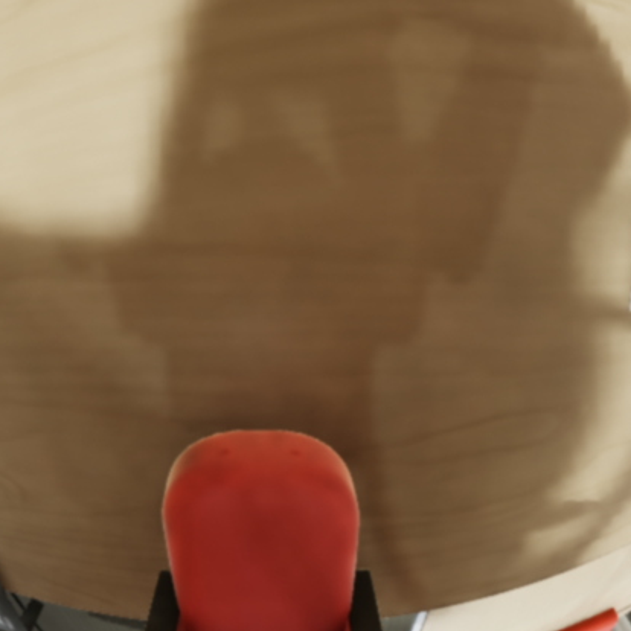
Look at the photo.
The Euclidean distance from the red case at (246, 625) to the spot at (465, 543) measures 9.0 centimeters.
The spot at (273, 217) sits 9.2 centimeters from the camera.
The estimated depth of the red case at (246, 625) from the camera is 7.2 centimeters.
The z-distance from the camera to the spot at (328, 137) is 8.7 centimeters.
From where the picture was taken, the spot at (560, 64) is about 8.5 centimeters away.
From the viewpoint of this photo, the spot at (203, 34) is 7.7 centimeters away.
